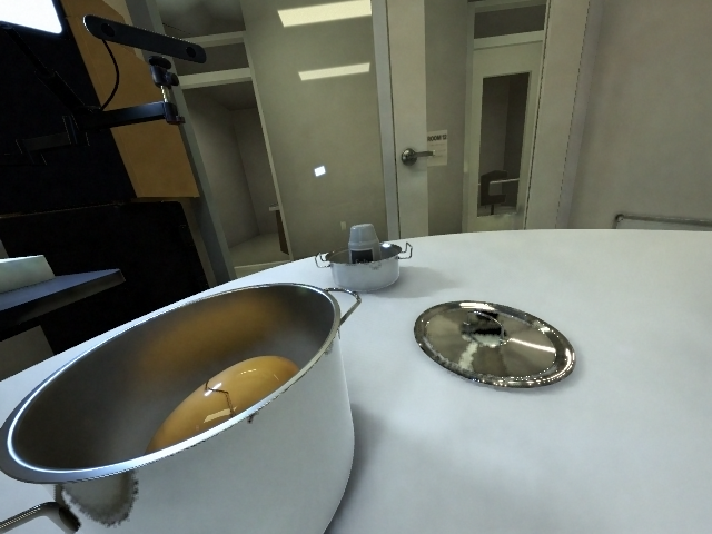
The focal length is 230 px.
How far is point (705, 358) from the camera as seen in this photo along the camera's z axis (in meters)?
0.130

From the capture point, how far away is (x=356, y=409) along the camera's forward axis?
4.90 inches

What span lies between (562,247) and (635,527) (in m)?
0.365

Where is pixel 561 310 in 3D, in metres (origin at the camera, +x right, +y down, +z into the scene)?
(0.171, 0.037, 0.190)

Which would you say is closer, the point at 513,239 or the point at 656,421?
the point at 656,421

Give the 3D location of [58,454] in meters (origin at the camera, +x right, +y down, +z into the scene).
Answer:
(-0.084, 0.053, 0.064)

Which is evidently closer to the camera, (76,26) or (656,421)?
(656,421)

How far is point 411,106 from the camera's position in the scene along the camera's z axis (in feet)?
3.784

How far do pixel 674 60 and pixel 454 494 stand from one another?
164.6cm

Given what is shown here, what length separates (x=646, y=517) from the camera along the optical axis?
7.5cm

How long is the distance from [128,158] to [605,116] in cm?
208.7

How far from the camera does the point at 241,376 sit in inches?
3.64

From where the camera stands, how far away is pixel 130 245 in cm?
90.6

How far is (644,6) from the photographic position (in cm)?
92.3

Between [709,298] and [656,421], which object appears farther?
[709,298]

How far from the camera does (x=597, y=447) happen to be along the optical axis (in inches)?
3.75
